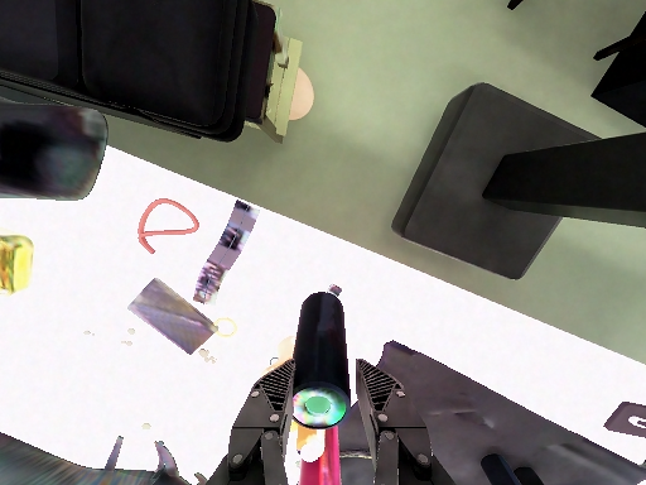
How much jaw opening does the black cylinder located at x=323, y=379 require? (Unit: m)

0.042 metres

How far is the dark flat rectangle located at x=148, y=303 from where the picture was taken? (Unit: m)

0.374 metres

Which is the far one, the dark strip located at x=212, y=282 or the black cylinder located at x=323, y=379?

The dark strip

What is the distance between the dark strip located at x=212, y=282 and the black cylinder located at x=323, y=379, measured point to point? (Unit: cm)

29.9 centimetres

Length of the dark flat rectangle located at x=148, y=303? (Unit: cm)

14.1 centimetres

